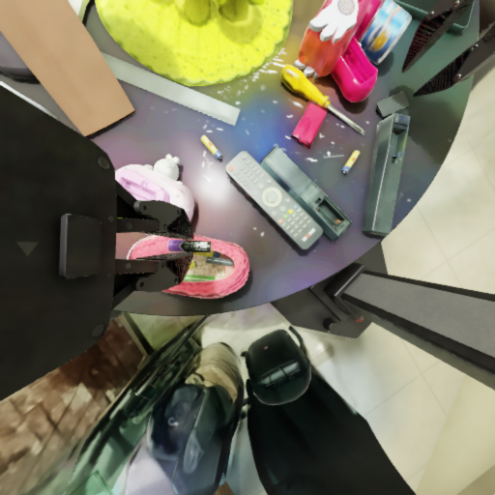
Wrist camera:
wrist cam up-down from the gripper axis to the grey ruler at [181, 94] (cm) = up by 25.3
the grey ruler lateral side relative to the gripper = left
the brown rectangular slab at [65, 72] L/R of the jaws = left
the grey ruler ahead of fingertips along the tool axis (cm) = 6.3
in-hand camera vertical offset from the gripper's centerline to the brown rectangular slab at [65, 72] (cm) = up by 25.8
